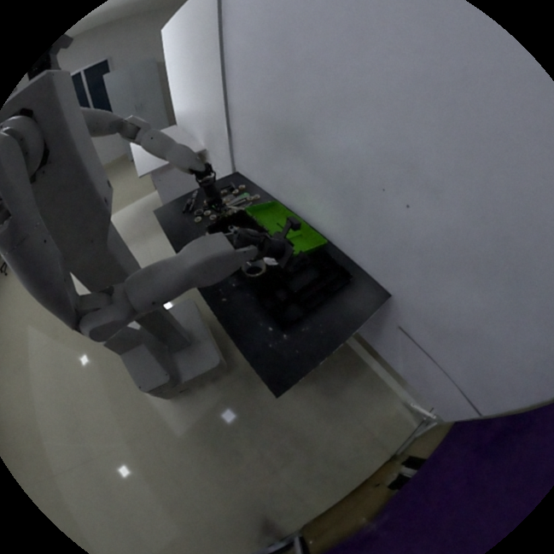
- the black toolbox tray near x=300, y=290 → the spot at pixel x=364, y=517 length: 115.3 cm
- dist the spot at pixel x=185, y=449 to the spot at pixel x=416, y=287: 154.3 cm
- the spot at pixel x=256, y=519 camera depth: 81.8 cm
